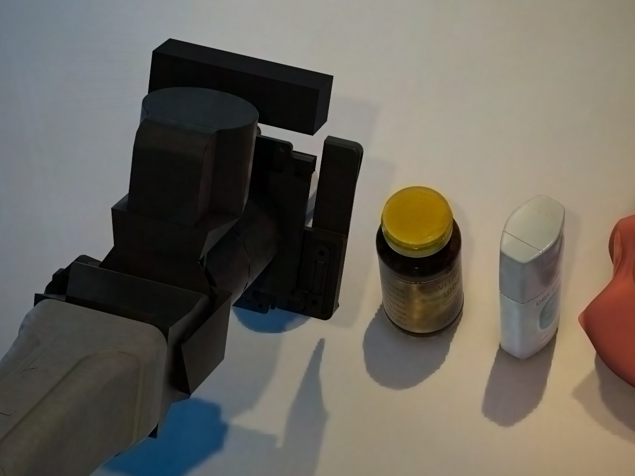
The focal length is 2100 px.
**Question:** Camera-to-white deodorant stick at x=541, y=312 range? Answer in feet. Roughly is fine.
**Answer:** 4 ft.

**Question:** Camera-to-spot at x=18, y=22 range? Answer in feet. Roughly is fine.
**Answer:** 5 ft.

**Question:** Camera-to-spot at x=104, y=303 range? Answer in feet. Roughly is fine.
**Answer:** 3 ft.

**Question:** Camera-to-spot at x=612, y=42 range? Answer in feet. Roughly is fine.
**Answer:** 5 ft.

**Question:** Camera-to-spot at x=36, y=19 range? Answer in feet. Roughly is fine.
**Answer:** 5 ft.

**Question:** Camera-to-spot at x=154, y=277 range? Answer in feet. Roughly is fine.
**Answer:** 3 ft.

